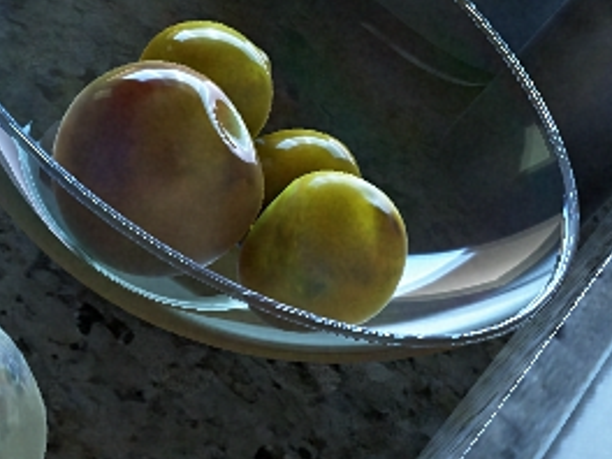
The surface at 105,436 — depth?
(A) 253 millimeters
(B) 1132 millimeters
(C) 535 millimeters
(C)
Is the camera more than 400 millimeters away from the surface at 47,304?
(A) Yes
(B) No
(A)
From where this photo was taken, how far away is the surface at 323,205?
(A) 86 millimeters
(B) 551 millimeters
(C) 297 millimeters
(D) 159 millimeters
(B)
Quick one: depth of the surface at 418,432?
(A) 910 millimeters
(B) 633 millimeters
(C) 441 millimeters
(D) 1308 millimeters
(B)
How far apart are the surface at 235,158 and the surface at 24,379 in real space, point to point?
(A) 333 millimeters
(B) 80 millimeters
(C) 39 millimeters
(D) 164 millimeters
(D)
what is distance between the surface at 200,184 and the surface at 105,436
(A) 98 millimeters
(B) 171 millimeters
(A)
